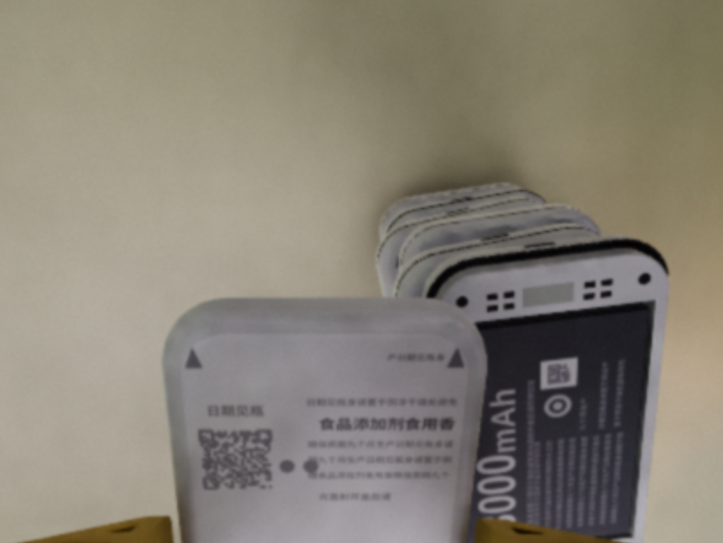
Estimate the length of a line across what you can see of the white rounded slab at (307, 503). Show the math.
True span ~ 5.7 cm
Opposite edges: (177, 503), (469, 503)
Span in pixels = 469 - 177 = 292 px
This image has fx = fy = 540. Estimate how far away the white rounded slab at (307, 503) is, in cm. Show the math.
Distance = focal length * true span / span in pixels = 540 * 5.7 / 292 = 10.5 cm
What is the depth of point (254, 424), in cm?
9.9
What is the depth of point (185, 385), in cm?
9.6
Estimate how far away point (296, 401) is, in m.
0.097
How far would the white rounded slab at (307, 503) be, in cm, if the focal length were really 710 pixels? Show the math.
Distance = focal length * true span / span in pixels = 710 * 5.7 / 292 = 13.9 cm
